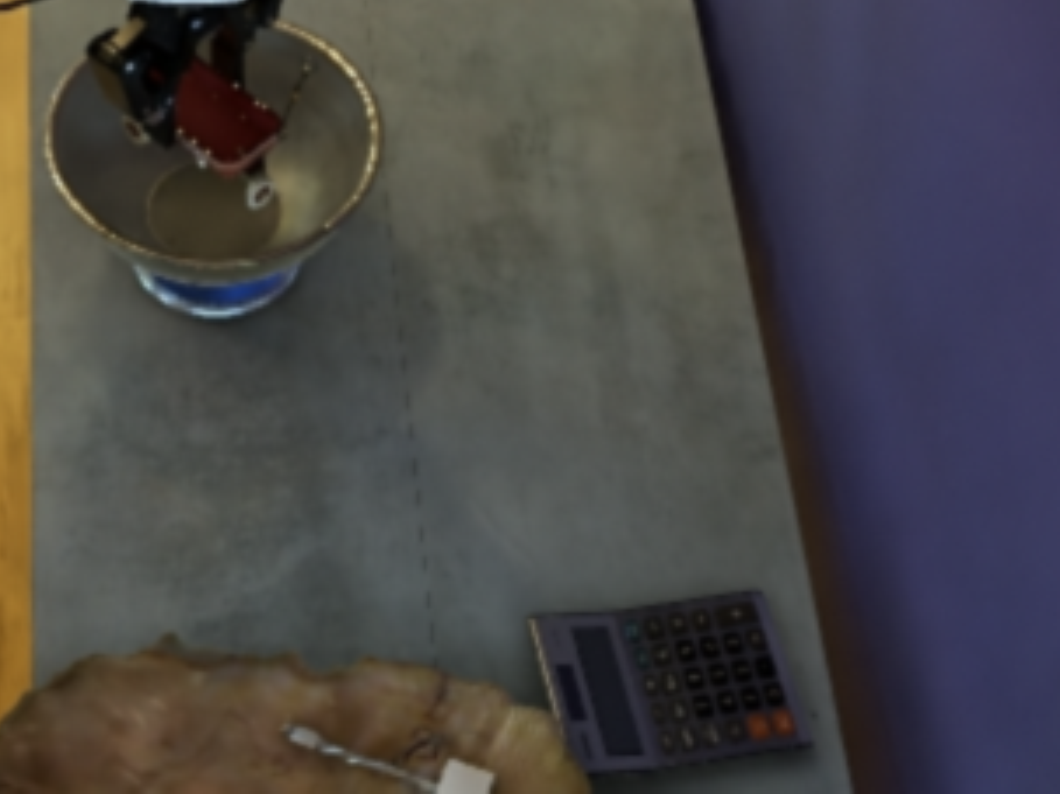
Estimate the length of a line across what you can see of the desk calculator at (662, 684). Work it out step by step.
Physical span ≈ 14.0 cm
Endpoints: (549, 701), (786, 667)
Span in the image = √((786 - 549)² + (701 - 667)²) = 239 px
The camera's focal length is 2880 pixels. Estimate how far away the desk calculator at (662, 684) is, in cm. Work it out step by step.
Distance from the camera = focal length × physical span / span in the image = 2880 × 14.0 / 239 = 168.7 cm
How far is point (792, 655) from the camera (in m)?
1.639
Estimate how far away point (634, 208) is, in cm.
183.7
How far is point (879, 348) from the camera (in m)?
1.609
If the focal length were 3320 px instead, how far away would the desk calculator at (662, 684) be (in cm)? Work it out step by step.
Distance from the camera = focal length × physical span / span in the image = 3320 × 14.0 / 239 = 194.5 cm
